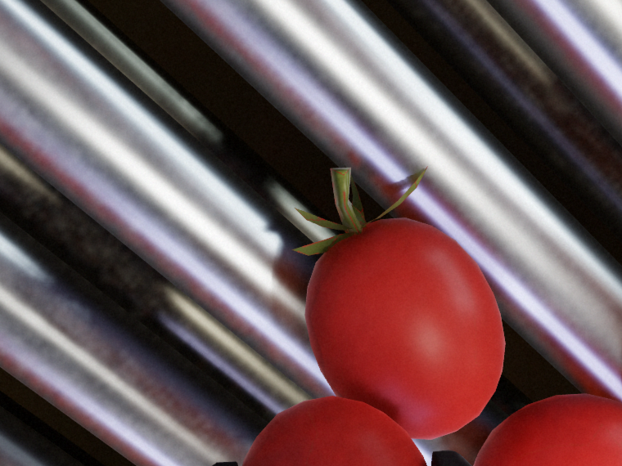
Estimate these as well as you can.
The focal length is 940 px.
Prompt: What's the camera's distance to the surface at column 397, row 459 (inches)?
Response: The camera is 4.1 inches from the surface at column 397, row 459.

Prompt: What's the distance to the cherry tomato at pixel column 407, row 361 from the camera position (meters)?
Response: 0.121 meters or so.

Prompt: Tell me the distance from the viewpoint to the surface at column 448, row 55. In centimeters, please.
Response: I'd estimate 19.3 centimeters.

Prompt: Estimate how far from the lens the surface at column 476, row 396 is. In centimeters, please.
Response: I'd estimate 12.6 centimeters.

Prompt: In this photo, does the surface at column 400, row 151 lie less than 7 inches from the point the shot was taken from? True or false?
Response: True

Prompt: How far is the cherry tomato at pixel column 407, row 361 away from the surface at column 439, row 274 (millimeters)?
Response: Around 12 millimeters, point to point.

